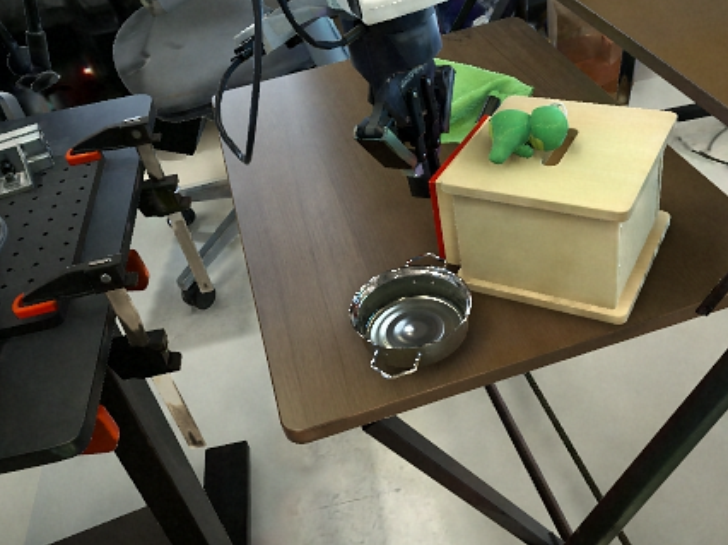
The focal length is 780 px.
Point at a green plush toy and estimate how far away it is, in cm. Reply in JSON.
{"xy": [511, 130], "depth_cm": 60.7}
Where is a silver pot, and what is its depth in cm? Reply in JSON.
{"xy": [390, 311], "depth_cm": 66.9}
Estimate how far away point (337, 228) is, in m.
0.78
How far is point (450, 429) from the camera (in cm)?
145.7
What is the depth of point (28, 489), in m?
1.50
